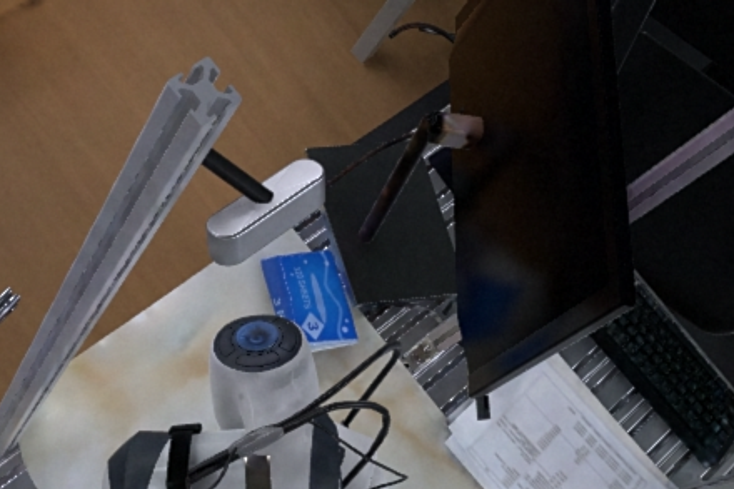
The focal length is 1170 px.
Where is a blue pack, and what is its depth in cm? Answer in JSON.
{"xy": [316, 294], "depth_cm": 152.0}
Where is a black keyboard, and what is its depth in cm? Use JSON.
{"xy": [681, 371], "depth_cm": 169.6}
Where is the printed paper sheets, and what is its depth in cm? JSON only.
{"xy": [558, 474], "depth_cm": 160.6}
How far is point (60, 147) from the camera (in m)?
2.363
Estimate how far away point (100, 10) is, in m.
2.487
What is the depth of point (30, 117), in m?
2.364
